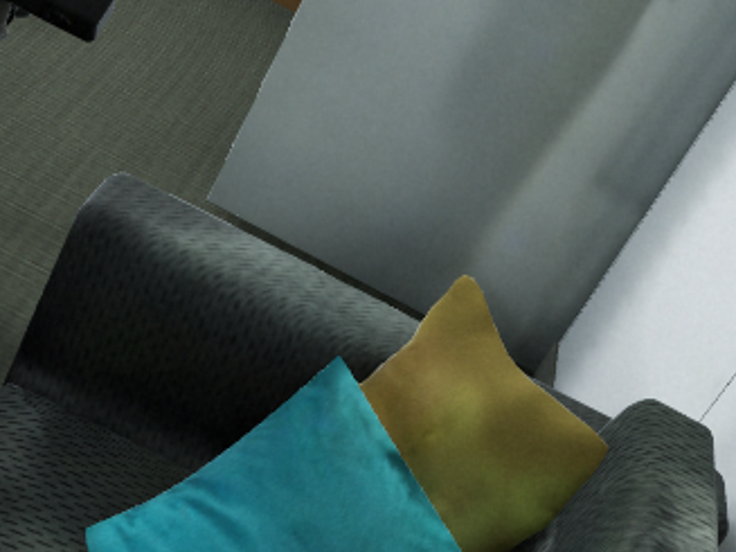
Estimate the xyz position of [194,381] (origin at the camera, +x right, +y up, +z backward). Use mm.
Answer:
(-188, -115, -1509)

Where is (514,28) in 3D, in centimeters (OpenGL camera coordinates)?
(27.1, 45.8, -256.2)

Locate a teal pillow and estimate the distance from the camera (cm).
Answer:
(329, 519), 118.9 cm

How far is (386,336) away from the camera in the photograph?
1.49 metres

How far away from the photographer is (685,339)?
6.749 ft

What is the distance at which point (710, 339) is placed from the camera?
1949 millimetres

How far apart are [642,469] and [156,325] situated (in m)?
0.54

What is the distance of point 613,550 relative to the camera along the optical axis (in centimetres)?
119.3

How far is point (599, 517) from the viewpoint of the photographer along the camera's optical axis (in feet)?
4.13

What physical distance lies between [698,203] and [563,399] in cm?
92.4

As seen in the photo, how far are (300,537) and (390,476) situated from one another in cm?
9.4

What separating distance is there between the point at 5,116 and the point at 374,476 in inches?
69.70

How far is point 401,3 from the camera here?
257.9 centimetres

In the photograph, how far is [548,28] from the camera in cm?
255.1

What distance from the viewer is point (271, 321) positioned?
1457 millimetres
